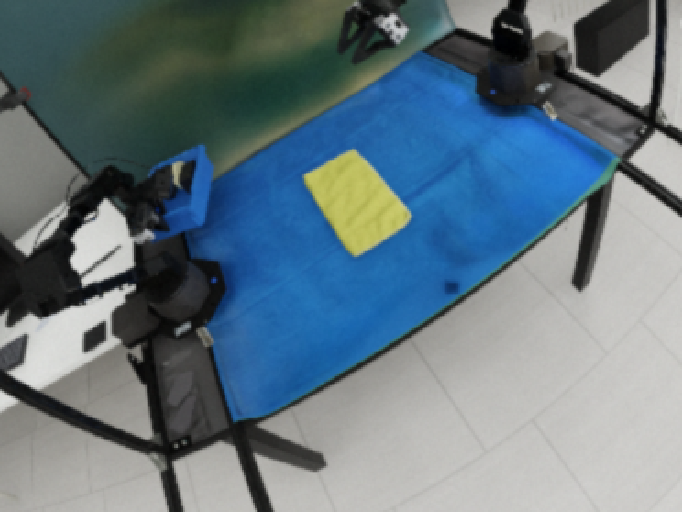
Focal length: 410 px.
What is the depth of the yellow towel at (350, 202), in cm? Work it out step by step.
True size ~ 15.1 cm
Endpoints: (326, 219), (384, 181)
Size in pixels = sqrt((384 - 326)**2 + (219 - 181)**2) = 69 px
Depth = focal length * true size / size in pixels = 410 * 15.1 / 69 = 89.7 cm
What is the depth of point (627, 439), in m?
0.73
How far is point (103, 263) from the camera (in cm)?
119.8
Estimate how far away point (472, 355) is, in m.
1.19
